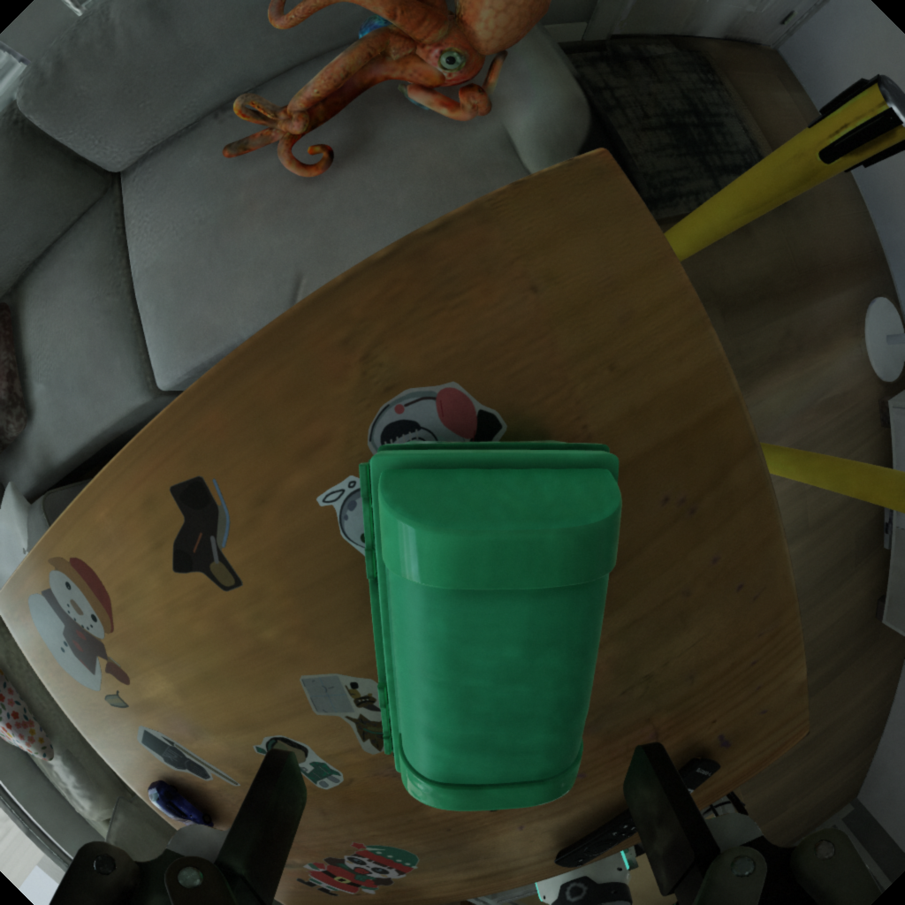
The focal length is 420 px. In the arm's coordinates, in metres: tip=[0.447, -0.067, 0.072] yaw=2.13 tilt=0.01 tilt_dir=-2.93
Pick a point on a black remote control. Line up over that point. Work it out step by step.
Black remote control: at (596, 838)
Going straight down, the gripper lands at: (463, 723)
Gap right in the picture ~ 0.111 m
Gap up in the picture ~ -0.238 m
Picture right, in the arm's axes = (cos(yaw), sin(yaw)) = (cos(2.13), sin(2.13)) = (-0.531, 0.848)
Picture up, in the arm's axes = (-sin(yaw), cos(yaw)) = (-0.848, -0.531)
Move = gap right * picture right + gap up * picture up = 0.111 * (-0.531, 0.848) + (-0.238) * (-0.848, -0.531) = (0.143, 0.221) m
New position = tip + move = (0.447, -0.067) + (0.143, 0.221) = (0.590, 0.154) m
Length of the move = sqrt(0.143**2 + 0.221**2) = 0.263 m
Already lined up (within 0.02 m)? 0.263 >= 0.02, so no
